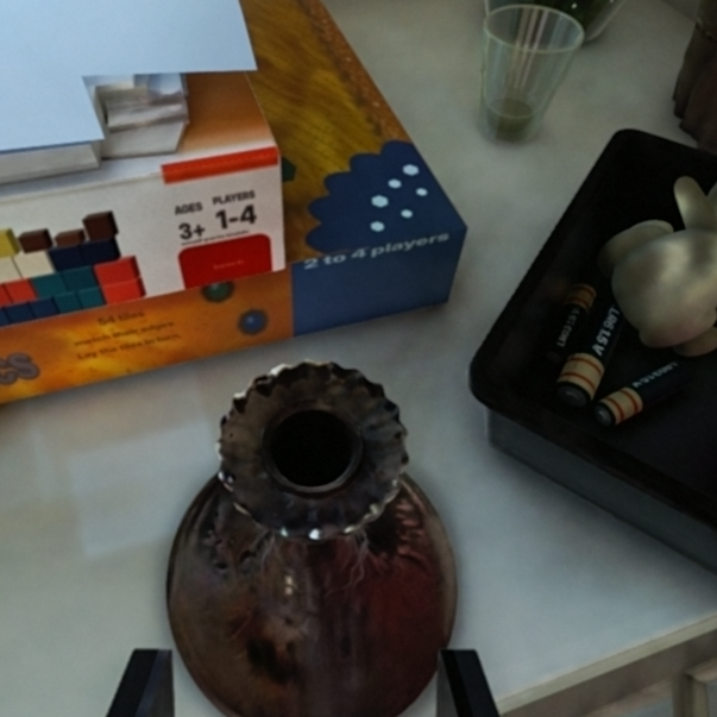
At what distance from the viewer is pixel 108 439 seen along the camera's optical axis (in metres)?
0.237

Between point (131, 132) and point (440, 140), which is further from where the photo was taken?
point (440, 140)

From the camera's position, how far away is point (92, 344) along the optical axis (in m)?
0.229

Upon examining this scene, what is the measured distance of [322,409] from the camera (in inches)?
6.03

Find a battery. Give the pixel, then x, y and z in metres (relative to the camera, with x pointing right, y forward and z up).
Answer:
(583,293), at (0.097, 0.276, 0.030)

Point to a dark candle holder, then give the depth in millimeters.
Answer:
(301,628), 192 millimeters

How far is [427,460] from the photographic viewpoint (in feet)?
0.793

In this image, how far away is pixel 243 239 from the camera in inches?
7.89

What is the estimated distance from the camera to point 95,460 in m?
0.232

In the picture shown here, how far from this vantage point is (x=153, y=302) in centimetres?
22.1

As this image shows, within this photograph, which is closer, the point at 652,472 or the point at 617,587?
the point at 652,472

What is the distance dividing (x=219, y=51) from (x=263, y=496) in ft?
0.450

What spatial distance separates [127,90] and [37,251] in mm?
56

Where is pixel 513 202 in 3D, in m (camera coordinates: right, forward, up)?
(0.081, 0.328, 0.084)

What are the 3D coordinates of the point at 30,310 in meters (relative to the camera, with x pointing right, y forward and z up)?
(-0.107, 0.194, 0.016)

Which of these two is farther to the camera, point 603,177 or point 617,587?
point 603,177

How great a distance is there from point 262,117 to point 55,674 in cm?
18.1

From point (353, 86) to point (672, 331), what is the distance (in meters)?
0.183

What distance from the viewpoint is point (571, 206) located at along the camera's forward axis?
0.825ft
